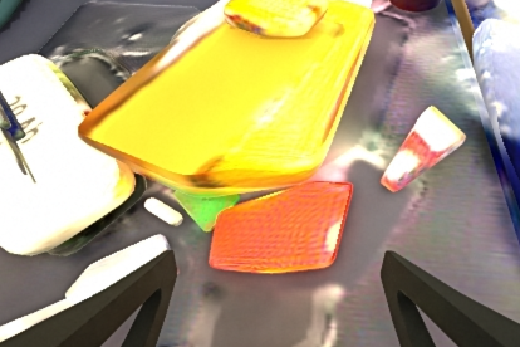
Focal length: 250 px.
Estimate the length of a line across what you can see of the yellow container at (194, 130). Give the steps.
Physical size ≈ 13.4 cm
Opposite edges: (157, 54), (337, 124)
Size in the image = √((337 − 157)² + (124 − 54)²) = 193 px
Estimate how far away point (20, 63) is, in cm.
19.4
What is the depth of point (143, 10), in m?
0.255
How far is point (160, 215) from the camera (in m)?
0.161
